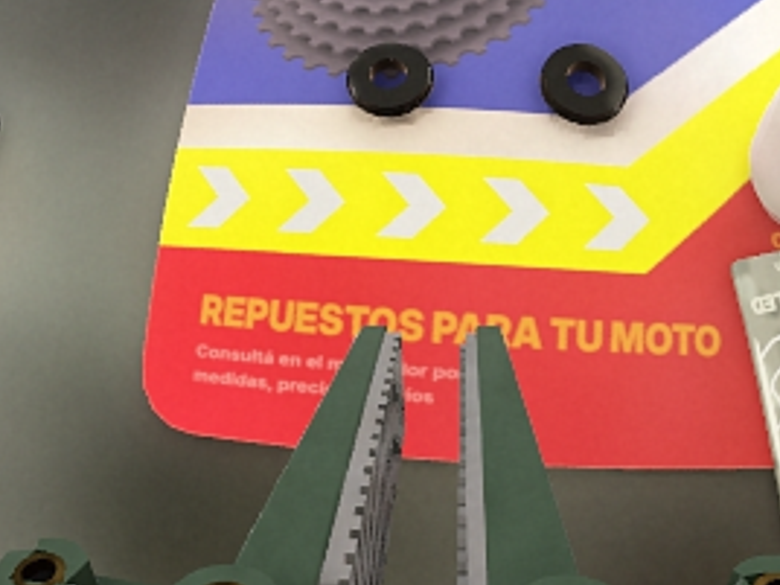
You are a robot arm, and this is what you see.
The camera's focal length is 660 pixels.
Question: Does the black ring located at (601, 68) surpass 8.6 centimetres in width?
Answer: No

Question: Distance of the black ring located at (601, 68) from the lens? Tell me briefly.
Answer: About 29.6 centimetres.

